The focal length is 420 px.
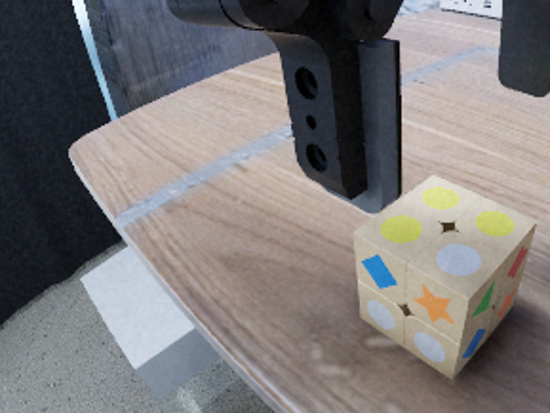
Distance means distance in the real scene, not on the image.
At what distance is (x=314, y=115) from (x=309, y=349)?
0.388ft

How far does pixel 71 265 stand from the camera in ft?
5.302

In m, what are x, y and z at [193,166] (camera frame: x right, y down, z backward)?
(-0.063, -0.030, -0.317)

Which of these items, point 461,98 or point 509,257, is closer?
point 509,257

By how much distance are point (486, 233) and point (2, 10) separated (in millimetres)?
1552

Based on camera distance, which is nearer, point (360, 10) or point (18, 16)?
point (360, 10)

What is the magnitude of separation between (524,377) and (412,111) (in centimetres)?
24.9

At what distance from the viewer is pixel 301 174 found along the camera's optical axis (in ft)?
0.916

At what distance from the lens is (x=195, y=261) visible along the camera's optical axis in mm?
228

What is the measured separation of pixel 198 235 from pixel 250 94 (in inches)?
8.71

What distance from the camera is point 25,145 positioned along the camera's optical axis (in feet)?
4.437

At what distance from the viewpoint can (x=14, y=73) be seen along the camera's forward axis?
1.230 meters

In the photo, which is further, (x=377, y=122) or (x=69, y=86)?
(x=69, y=86)

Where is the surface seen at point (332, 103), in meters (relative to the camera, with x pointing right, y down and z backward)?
(0.010, -0.018, -0.072)

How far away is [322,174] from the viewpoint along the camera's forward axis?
0.085 meters

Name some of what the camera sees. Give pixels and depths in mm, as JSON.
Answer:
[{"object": "wooden puzzle cube", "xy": [438, 244], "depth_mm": 134}]

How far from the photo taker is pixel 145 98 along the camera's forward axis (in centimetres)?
161.3

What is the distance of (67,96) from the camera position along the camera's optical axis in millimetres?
1387
